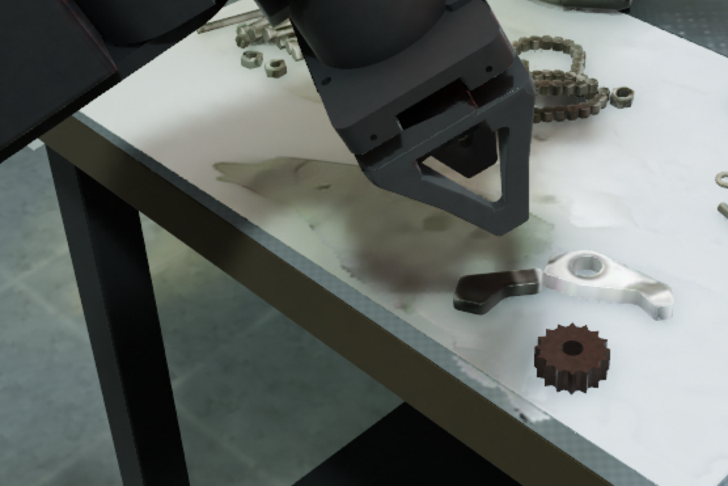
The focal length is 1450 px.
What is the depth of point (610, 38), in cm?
83.0
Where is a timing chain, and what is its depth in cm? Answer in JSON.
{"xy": [589, 88], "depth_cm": 77.2}
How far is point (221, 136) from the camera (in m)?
0.765
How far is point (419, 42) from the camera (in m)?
0.499
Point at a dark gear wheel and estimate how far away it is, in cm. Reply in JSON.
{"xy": [566, 358], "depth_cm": 60.9}
